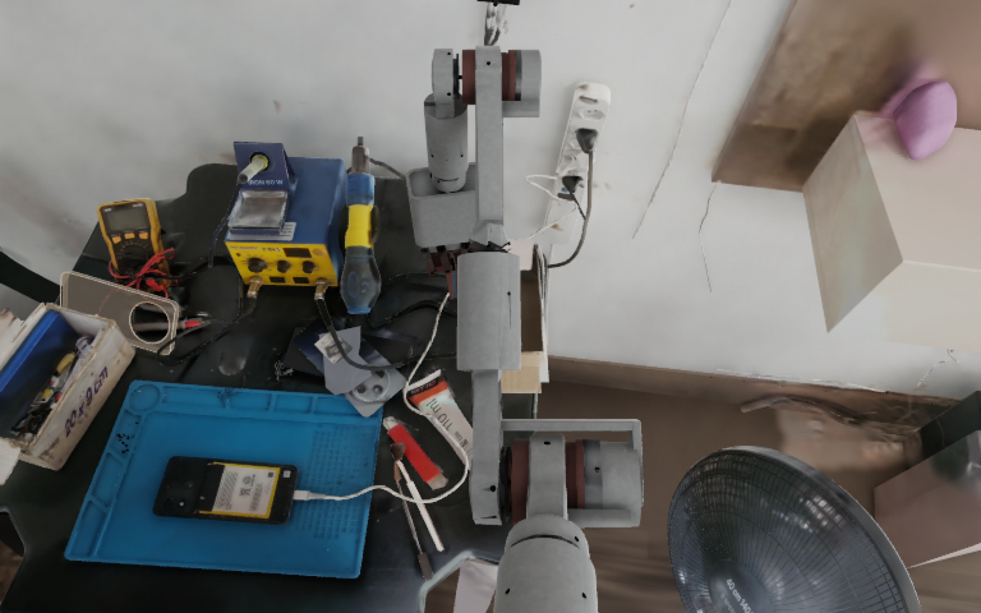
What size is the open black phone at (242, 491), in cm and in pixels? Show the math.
Physical span ≈ 21.0 cm
Opposite edges: (159, 485), (325, 497)
Span in pixels = √((325 − 159)² + (497 − 485)²) = 166 px
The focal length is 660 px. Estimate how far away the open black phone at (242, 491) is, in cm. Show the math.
Depth = focal length × physical span / span in pixels = 660 × 21.0 / 166 = 83.5 cm
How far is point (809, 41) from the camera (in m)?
0.843
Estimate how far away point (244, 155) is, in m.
0.938
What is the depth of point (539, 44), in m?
0.921
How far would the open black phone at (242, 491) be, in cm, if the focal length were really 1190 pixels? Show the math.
Depth = focal length × physical span / span in pixels = 1190 × 21.0 / 166 = 150.5 cm
